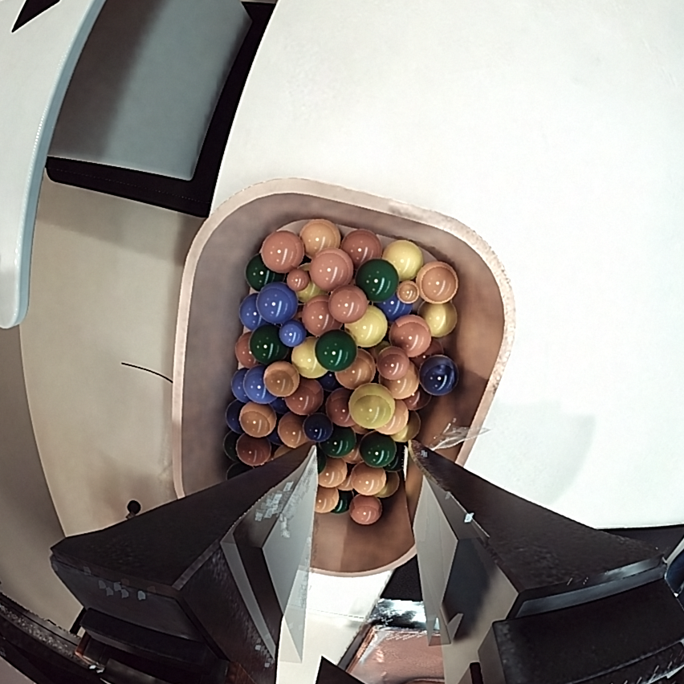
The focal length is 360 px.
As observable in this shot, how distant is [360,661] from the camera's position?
262 millimetres

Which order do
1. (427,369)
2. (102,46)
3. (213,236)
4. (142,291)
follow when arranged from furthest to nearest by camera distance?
(142,291), (102,46), (427,369), (213,236)

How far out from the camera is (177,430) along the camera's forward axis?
0.137m

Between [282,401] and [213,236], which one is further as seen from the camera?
[282,401]

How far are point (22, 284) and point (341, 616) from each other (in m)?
0.370

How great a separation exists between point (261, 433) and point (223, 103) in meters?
0.770

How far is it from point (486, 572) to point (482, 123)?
6.69 inches

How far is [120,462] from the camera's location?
1206 millimetres

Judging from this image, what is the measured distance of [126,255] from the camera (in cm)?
95.2

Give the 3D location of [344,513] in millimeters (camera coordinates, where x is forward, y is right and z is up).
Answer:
(190, 0, -97)

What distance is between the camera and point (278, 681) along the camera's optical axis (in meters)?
0.325

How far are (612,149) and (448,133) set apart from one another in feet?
0.297

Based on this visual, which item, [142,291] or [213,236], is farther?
[142,291]

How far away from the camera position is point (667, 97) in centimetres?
11.2

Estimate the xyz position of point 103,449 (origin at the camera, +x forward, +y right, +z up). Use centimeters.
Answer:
(119.9, -95.5, -43.2)

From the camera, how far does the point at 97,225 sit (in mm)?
932

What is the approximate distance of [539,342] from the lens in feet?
0.543
